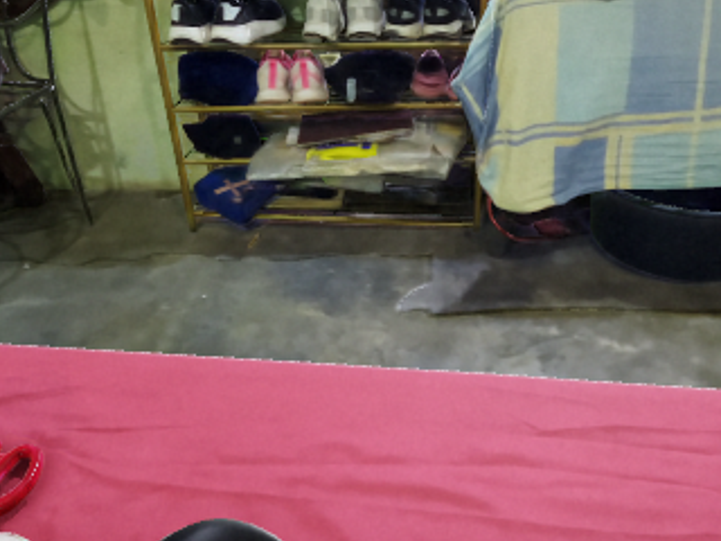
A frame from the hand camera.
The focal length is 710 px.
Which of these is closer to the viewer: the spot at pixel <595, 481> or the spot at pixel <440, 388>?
Going with the spot at pixel <595, 481>.

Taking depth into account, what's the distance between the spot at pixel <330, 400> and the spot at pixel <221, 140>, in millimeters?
The distance is about 1734 millimeters.

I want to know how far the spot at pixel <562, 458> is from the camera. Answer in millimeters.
333 millimeters from the camera.

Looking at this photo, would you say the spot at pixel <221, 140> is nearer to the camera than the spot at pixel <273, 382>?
No.

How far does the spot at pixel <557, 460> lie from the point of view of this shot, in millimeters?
About 332 millimeters from the camera.

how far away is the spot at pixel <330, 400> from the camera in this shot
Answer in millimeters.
It's about 386 millimeters away.

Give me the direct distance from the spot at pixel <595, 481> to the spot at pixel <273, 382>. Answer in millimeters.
~177 millimeters

